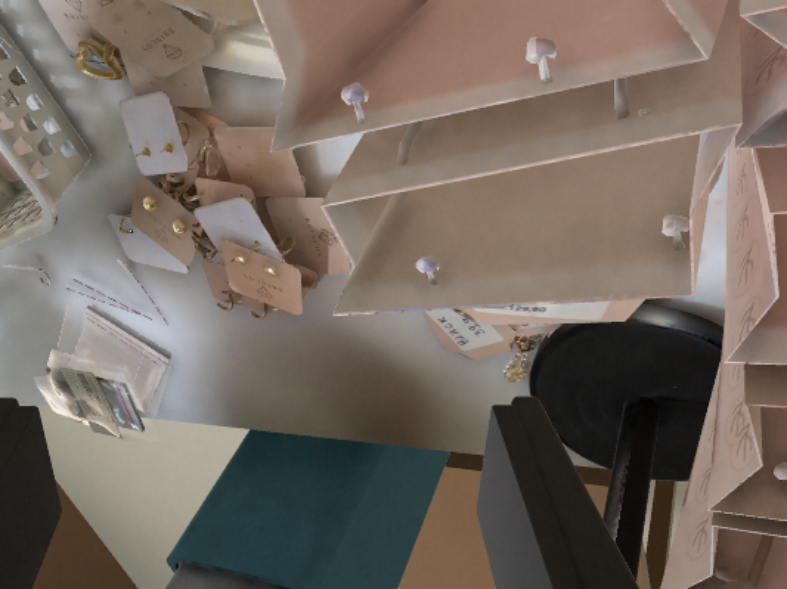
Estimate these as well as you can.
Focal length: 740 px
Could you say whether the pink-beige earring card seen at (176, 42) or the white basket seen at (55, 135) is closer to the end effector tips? The pink-beige earring card.
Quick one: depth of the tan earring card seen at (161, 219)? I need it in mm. 456 mm.
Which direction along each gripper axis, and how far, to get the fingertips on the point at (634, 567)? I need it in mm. Right: 143 mm / down: 176 mm / forward: 127 mm.
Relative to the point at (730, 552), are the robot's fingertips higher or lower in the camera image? Higher.
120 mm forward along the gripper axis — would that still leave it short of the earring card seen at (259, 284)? Yes.
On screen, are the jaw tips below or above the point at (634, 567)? Above.
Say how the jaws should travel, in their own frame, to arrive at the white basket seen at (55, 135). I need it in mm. Left: 147 mm / down: 57 mm / forward: 342 mm.
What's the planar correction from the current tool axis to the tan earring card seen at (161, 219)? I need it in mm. Left: 87 mm / down: 106 mm.
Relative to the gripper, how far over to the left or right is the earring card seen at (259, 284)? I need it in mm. Left: 24 mm.
